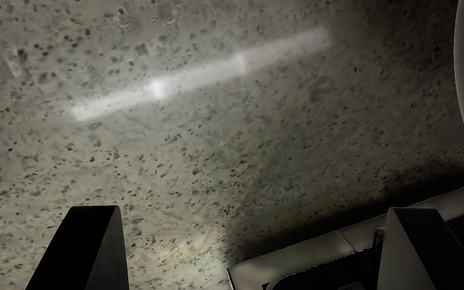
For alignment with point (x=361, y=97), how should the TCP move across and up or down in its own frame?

right 83 mm / down 52 mm

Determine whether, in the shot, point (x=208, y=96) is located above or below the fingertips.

above

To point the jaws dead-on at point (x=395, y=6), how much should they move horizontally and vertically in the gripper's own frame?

right 93 mm / up 9 mm

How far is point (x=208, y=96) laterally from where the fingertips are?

left 17 mm

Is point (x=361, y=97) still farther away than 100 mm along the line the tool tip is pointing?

yes

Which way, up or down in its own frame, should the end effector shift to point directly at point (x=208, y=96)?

down

